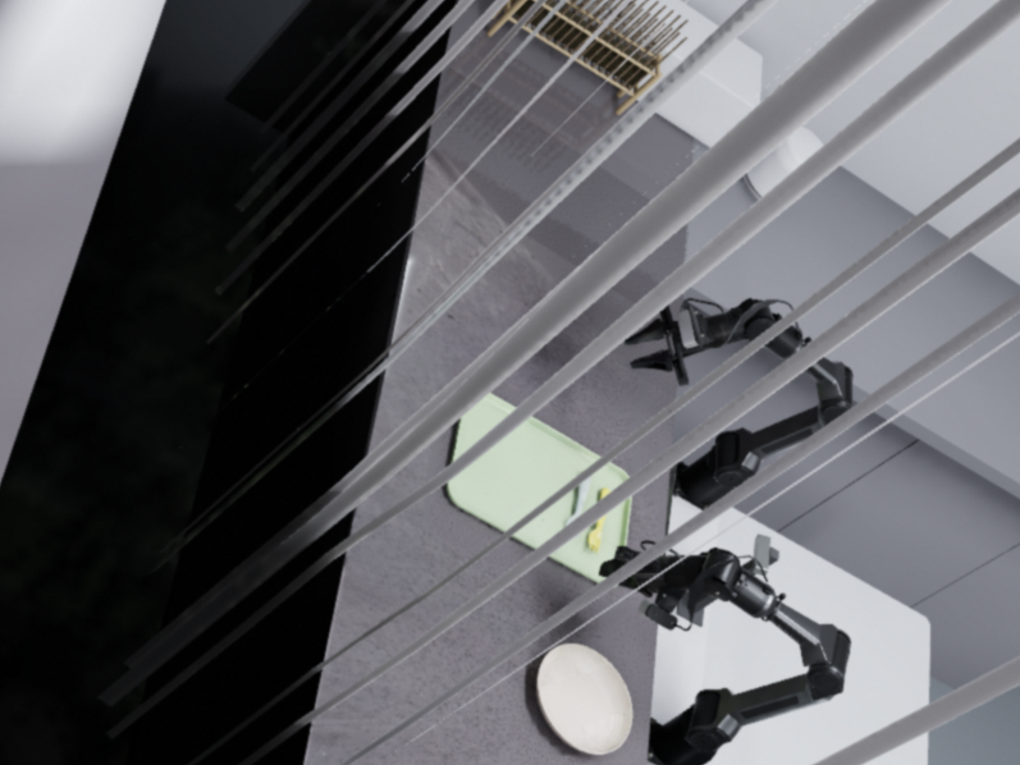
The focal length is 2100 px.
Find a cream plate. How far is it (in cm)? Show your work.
Location: (579, 697)
Endpoints: (544, 659), (625, 740)
Apparent span = sqrt((625 - 544)^2 + (740 - 659)^2) = 115 px
Actual span: about 19.1 cm
Distance from the camera = focal length * actual span / apparent span = 2100 * 19.1 / 115 = 348.8 cm
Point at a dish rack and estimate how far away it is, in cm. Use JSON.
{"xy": [599, 49], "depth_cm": 425.5}
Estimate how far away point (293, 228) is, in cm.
450.8
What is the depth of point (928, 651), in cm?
430.3
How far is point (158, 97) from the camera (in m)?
4.707
